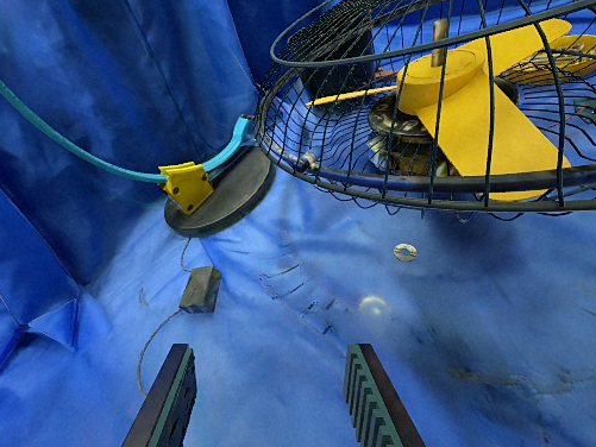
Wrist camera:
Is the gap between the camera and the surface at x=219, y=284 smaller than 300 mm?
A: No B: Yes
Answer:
B: Yes
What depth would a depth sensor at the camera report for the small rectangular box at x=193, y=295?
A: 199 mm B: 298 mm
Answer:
A: 199 mm
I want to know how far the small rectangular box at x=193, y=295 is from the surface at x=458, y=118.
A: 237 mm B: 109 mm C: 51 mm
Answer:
A: 237 mm
